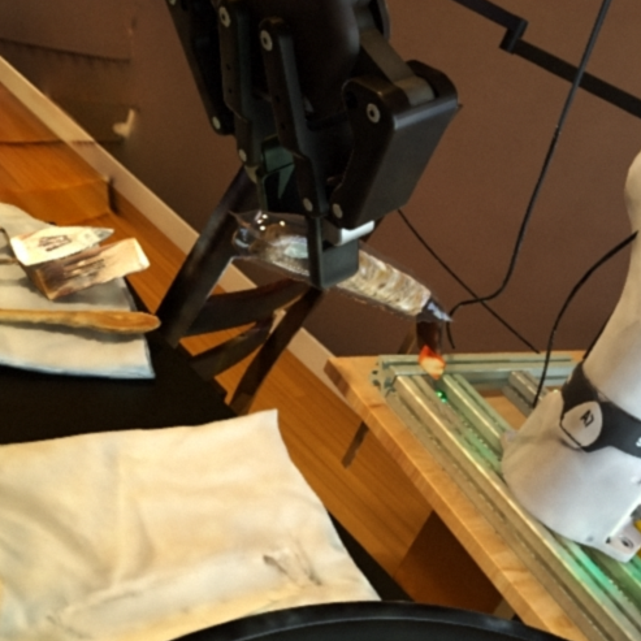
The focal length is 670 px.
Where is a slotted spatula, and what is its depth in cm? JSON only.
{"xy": [33, 255], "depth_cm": 68.3}
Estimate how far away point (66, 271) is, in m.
0.672
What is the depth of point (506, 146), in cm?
176.9
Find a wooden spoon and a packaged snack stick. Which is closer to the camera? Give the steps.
Wooden spoon: at (131, 319), depth: about 65.5 cm
Packaged snack stick: at (389, 284), depth: about 32.4 cm
Depths: 32.4 < 65.5
Closer to the camera: packaged snack stick
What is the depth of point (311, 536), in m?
0.534
